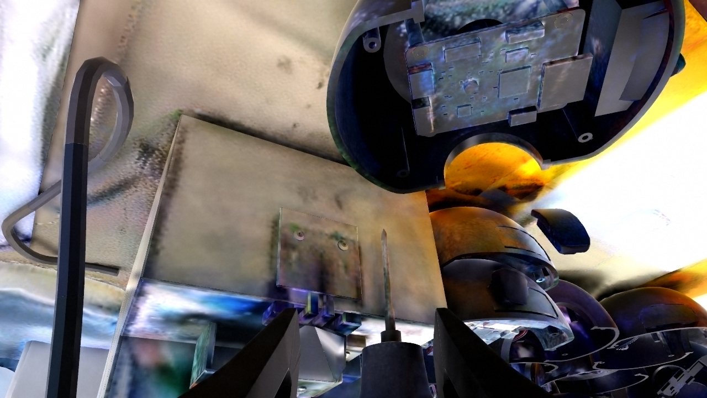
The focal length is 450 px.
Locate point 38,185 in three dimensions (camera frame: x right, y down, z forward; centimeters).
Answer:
(-15.4, -0.7, 22.0)

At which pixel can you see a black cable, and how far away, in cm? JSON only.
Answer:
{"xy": [79, 129], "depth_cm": 10.7}

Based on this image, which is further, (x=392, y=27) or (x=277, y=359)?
(x=392, y=27)

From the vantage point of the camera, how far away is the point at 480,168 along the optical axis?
233 mm

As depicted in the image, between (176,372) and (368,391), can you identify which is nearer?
(368,391)

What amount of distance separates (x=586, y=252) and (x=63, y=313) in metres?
0.314

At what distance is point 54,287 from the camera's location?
28.5cm

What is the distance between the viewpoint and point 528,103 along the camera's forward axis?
0.156m

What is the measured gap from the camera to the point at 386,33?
151 mm

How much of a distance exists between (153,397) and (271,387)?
114mm

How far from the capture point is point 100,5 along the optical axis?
0.152 meters

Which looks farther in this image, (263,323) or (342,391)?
(342,391)

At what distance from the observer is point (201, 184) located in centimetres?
17.1

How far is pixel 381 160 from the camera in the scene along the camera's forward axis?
17.4 centimetres

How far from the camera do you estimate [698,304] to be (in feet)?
1.133

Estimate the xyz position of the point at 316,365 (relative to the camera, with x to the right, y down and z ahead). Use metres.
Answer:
(-0.014, 0.064, 0.174)

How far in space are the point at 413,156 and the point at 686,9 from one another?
4.42 inches

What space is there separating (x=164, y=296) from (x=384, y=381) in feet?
0.262
